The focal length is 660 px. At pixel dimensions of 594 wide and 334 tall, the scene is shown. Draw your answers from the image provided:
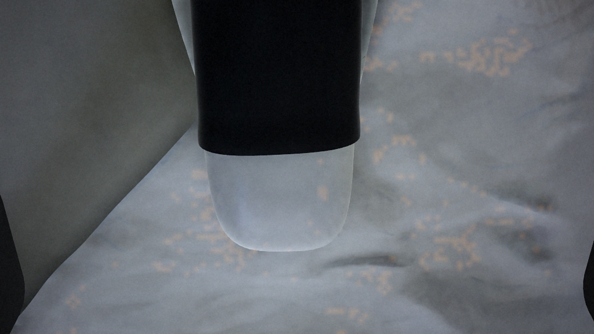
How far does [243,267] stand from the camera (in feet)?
0.472

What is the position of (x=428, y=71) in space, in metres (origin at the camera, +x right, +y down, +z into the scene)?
(0.026, -0.019, 0.129)

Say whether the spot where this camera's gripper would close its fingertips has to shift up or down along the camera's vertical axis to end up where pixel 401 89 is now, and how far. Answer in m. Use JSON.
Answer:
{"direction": "up", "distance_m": 0.019}

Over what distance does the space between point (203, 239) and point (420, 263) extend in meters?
0.056

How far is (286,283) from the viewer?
0.504ft

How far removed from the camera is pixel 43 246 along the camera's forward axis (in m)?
0.161

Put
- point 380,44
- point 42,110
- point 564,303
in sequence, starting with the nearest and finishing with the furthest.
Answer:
point 380,44 → point 42,110 → point 564,303

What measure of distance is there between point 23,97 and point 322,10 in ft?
0.320

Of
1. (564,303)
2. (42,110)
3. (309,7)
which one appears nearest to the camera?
(309,7)

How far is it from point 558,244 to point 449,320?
0.108ft

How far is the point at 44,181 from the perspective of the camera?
0.154 meters

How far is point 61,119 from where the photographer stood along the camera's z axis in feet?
0.483

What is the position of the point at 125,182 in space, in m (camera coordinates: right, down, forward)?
(-0.040, 0.004, 0.154)

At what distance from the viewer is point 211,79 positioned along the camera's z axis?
7.5cm

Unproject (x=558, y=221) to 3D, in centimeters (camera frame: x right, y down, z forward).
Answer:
(6.3, 1.3, 16.0)

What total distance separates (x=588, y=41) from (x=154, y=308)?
0.110 m

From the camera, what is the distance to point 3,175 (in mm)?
153

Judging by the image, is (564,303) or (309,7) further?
(564,303)

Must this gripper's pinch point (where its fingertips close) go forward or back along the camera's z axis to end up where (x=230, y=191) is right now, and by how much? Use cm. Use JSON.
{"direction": "back", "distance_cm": 2.6}

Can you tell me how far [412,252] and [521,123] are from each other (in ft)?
0.131

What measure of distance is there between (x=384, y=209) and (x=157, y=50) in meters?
0.060

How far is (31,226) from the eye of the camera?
15.9cm

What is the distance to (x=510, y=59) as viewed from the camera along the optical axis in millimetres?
131

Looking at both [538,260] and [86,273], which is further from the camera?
[538,260]

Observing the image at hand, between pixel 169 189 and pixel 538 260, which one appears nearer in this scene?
pixel 169 189

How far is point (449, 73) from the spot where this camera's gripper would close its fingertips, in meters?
0.042

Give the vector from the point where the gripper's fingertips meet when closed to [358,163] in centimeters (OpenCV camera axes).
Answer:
(1.1, -0.4, 2.8)
